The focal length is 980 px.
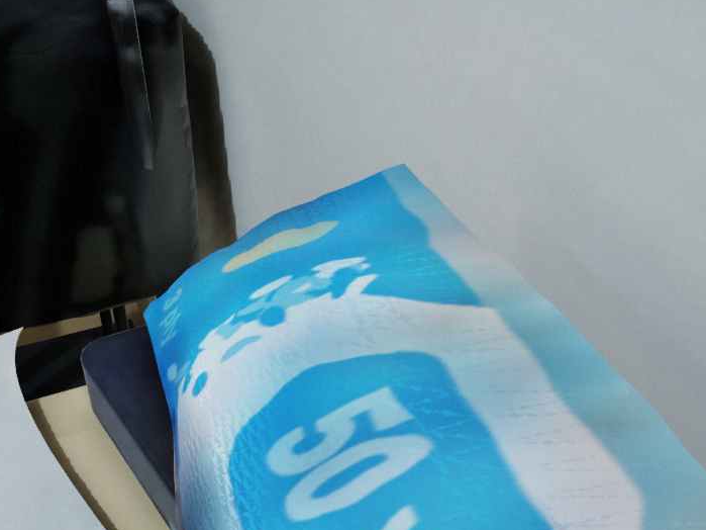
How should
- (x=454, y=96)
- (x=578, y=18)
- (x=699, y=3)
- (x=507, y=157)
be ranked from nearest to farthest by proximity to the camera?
(x=699, y=3) < (x=578, y=18) < (x=507, y=157) < (x=454, y=96)

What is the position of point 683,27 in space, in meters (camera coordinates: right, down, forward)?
(0.088, -0.063, 0.267)

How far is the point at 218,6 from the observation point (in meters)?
0.70

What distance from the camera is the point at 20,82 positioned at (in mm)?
662

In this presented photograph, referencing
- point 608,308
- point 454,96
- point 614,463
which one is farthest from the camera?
point 454,96

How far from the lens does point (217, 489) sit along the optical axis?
0.24 m

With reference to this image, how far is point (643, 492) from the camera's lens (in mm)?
220

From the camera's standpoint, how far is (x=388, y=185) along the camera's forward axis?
0.33m

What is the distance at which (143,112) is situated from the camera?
2.309 feet

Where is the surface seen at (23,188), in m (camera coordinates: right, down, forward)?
(-0.236, -0.055, 0.695)

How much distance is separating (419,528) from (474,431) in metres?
0.03

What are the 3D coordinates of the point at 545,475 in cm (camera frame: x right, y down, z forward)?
(4.3, 4.8, 22.2)

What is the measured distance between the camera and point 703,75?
26.4 centimetres

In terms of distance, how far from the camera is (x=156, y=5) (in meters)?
0.70

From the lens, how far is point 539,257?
36.5 centimetres

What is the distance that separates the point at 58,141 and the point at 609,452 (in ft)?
1.80

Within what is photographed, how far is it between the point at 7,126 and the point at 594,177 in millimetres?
477

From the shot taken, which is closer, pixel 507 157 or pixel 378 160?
pixel 507 157

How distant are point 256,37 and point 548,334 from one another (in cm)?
41.9

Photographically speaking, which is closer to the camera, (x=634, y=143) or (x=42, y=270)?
(x=634, y=143)

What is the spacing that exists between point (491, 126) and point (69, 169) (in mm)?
416

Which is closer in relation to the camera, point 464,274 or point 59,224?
point 464,274
